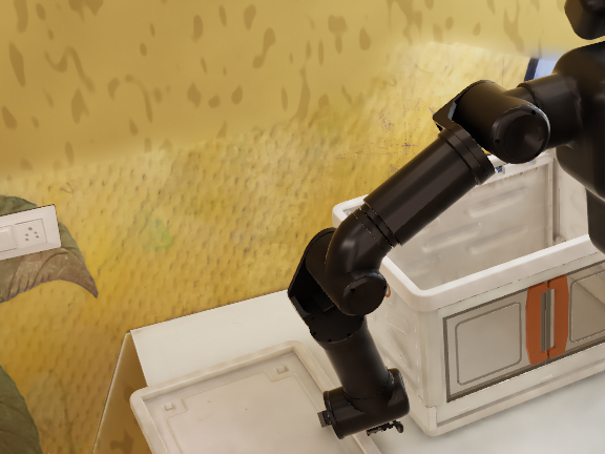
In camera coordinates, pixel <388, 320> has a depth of 2.2 metres.
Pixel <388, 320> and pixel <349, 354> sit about 0.4 metres from each other.
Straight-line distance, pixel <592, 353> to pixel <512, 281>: 0.3 metres.
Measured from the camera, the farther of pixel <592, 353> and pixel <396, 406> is pixel <592, 353>.
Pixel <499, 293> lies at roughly 2.1 metres from the camera.
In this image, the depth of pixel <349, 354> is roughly 1.8 metres.
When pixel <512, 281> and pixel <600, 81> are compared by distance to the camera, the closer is pixel <600, 81>.
